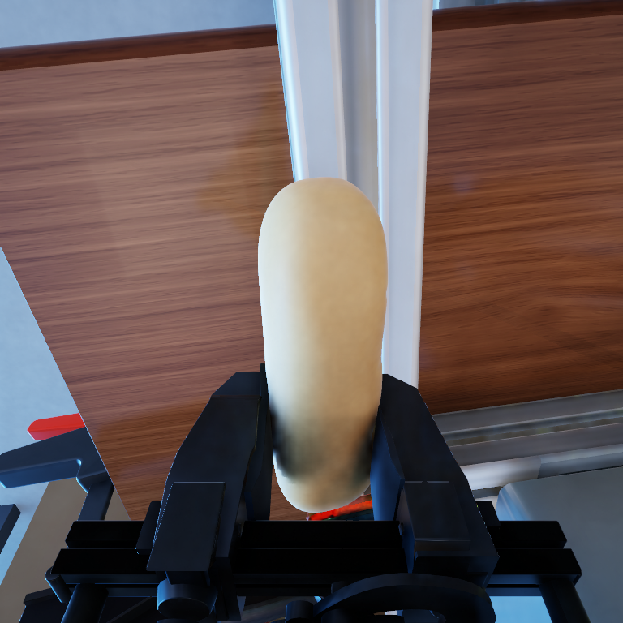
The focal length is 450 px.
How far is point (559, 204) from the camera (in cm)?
18.7
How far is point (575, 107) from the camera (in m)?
0.167
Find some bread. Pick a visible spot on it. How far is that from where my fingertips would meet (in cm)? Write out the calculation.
Where the fingertips would meet: pixel (320, 398), depth: about 12.5 cm
Bread: pixel (309, 341), depth: about 8.5 cm
Ahead = object depth - fingertip depth = 8.5 - 12.5 = -4.0 cm
Right of the fingertips: about -0.3 cm
Down from the fingertips: about -1.9 cm
Distance = sqrt(ahead^2 + right^2 + down^2) = sqrt((-4.0)^2 + (-0.3)^2 + (-1.9)^2) = 4.4 cm
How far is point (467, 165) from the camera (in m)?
0.174
